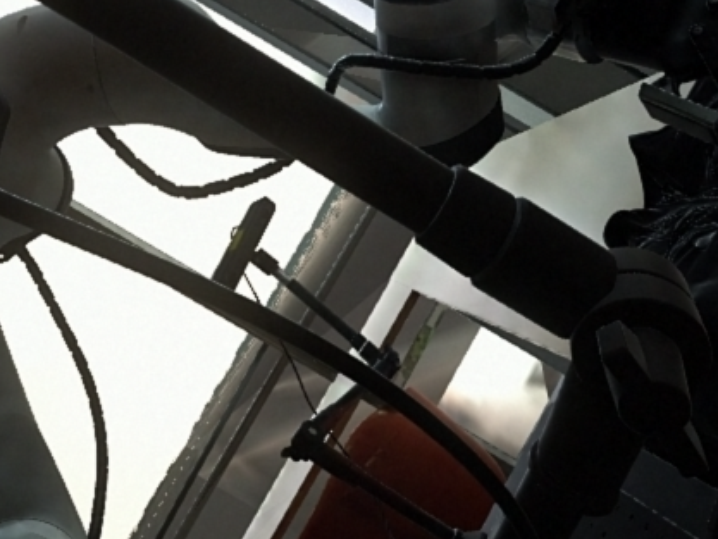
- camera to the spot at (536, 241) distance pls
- Its depth is about 203 millimetres.
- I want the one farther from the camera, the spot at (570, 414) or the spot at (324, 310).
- I think the spot at (324, 310).
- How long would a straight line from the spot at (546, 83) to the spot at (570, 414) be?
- Just about 1681 millimetres.
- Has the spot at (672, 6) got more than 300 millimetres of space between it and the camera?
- yes
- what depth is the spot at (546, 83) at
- It's roughly 1796 millimetres from the lens.
